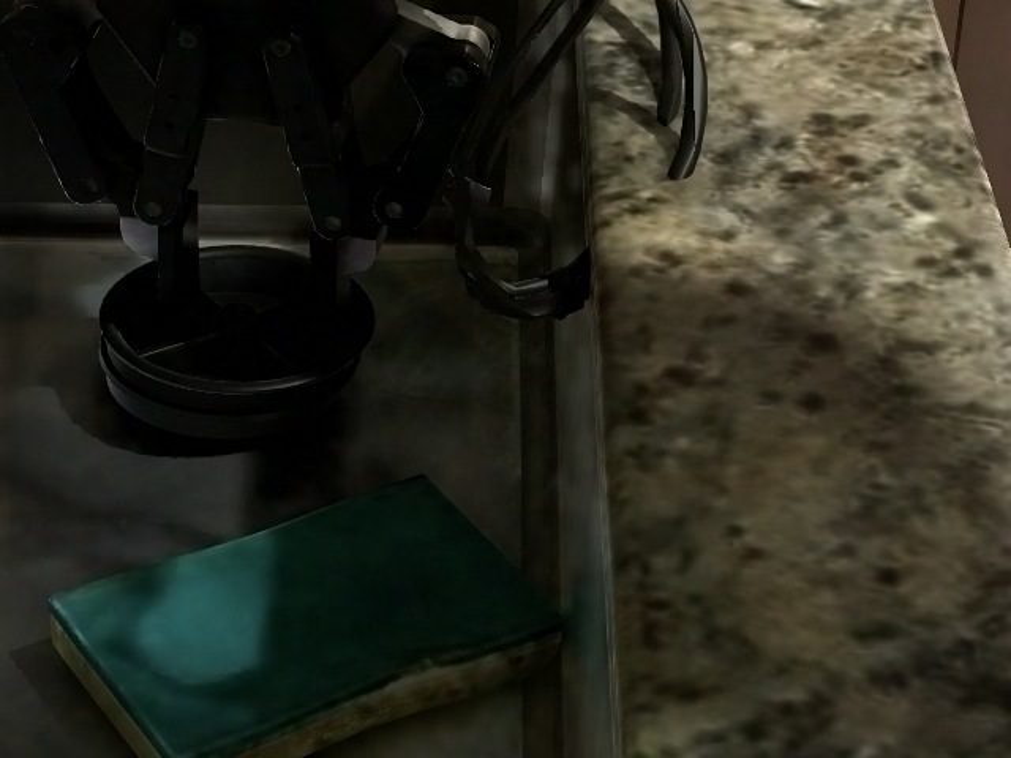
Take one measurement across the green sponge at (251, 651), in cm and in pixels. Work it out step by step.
Actual size ~ 11.7 cm
Edge pixels: (96, 702), (514, 565)
Apparent size = sqrt((514 - 96)**2 + (702 - 565)**2) = 440 px
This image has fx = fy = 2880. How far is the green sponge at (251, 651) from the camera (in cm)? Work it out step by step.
Depth = focal length * actual size / apparent size = 2880 * 11.7 / 440 = 76.6 cm
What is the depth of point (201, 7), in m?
0.781
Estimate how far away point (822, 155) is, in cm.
67.2
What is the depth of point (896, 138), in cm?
68.0
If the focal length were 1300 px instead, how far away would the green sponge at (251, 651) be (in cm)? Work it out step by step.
Depth = focal length * actual size / apparent size = 1300 * 11.7 / 440 = 34.6 cm
